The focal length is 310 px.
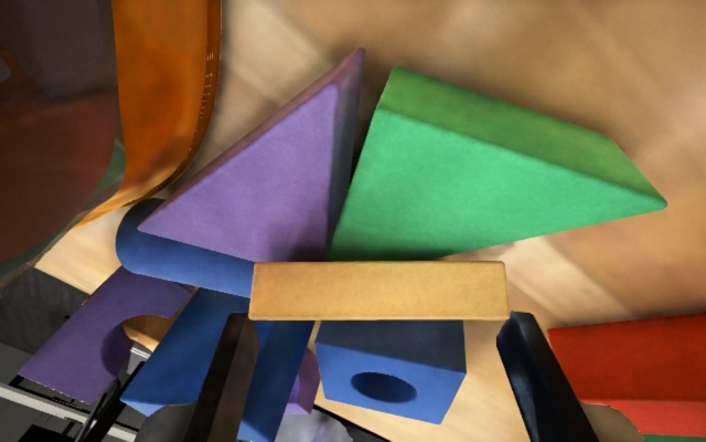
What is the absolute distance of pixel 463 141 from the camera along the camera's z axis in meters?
0.074

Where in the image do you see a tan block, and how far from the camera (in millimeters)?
(340, 286), 89 millimeters

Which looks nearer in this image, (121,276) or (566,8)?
(566,8)

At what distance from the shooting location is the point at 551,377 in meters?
0.084

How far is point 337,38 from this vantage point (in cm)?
9.9

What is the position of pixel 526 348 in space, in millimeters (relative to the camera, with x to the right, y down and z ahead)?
(52, 38, 93)

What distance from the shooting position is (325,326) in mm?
165

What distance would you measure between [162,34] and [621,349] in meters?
0.217

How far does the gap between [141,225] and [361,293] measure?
93mm

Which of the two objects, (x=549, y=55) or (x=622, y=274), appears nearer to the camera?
(x=549, y=55)

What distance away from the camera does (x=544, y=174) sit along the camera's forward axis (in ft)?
0.245

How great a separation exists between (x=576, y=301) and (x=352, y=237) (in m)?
0.124

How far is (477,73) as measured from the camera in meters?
0.097

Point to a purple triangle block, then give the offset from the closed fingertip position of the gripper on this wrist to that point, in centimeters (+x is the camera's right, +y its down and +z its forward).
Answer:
[257,201], offset (-4.0, -3.4, -1.8)

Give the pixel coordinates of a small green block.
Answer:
[495,157]

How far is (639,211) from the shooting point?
0.076 meters

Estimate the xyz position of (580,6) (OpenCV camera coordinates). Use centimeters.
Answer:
(6.0, -5.7, 8.2)

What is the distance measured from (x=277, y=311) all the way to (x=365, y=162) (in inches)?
1.87

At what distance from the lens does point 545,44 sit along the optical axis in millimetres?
89

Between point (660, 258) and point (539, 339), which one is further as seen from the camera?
point (660, 258)
